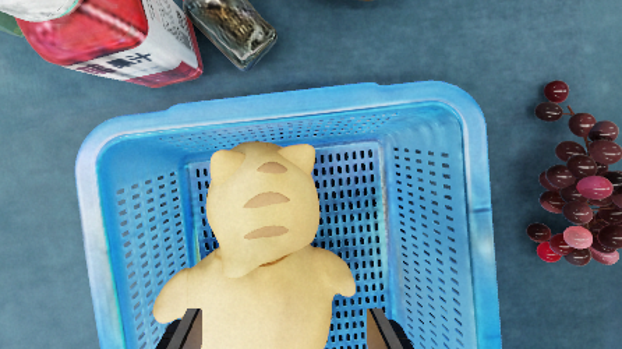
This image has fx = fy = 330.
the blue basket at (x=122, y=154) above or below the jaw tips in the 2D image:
above
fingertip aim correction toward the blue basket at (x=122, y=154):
left 11 centimeters, then up 8 centimeters
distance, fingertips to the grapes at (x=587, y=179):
25 centimeters
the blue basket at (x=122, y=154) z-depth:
23 centimeters
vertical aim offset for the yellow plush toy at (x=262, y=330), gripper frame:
down 4 centimeters
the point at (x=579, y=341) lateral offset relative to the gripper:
right 30 centimeters
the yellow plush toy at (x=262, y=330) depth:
22 centimeters
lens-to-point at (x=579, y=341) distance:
33 centimeters
